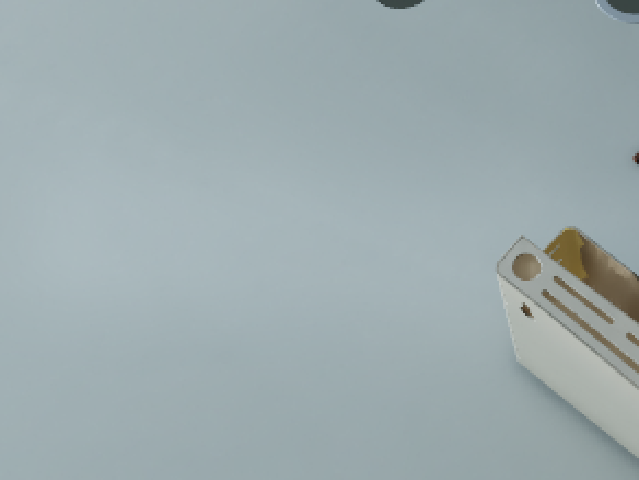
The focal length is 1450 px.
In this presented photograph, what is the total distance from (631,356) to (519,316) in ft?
0.34

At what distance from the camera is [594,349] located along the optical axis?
91.9cm

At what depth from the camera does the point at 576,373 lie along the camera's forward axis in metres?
0.99

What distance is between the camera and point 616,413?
0.99m

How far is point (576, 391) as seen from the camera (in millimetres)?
1028

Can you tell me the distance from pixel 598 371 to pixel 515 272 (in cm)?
8.4

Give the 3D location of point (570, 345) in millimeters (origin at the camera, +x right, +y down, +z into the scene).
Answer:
(166, 69, 950)

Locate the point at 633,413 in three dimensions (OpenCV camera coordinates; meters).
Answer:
(0.210, 0.115, 0.956)

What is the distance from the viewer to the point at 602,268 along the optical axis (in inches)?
40.33

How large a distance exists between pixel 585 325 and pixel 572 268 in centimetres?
14.1

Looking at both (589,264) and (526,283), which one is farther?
(589,264)

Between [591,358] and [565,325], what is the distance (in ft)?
0.09

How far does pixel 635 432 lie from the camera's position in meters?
0.99

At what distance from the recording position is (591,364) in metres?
0.94

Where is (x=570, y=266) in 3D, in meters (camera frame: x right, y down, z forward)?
(0.185, 0.019, 1.062)

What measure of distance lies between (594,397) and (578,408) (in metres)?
0.06

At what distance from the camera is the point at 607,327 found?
92.4 cm

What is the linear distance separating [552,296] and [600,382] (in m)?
0.07

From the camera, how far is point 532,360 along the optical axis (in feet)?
3.47
